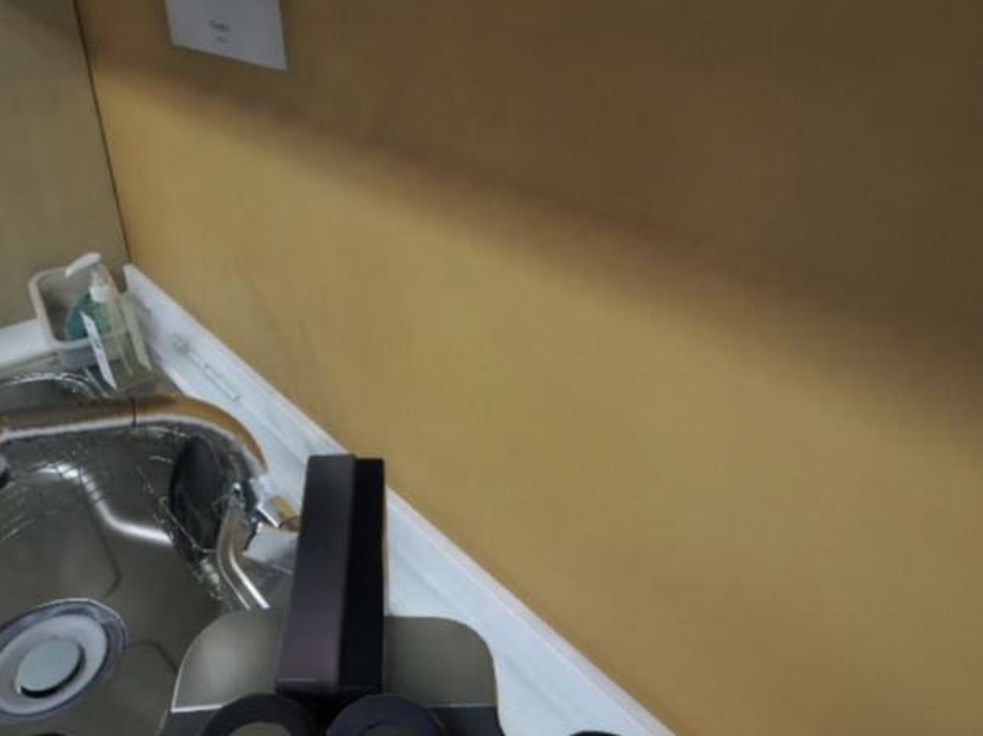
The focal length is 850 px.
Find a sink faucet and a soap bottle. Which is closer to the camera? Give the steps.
Sink faucet: at (260, 495), depth ≈ 85.6 cm
Soap bottle: at (115, 325), depth ≈ 121.4 cm
Compare the depths: 85.6 < 121.4
Answer: sink faucet
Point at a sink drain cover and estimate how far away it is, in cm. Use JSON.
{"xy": [74, 666], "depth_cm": 105.3}
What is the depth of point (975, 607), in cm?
40.8
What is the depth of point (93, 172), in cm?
144.3
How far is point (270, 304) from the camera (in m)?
1.044
